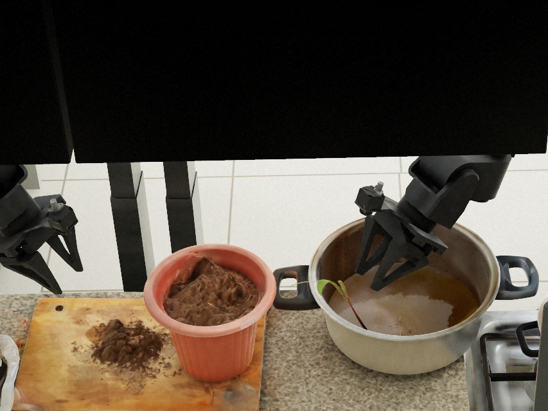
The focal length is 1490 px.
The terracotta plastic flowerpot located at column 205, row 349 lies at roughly 1.93 m from the camera.
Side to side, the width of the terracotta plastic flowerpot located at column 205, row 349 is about 0.16 m.
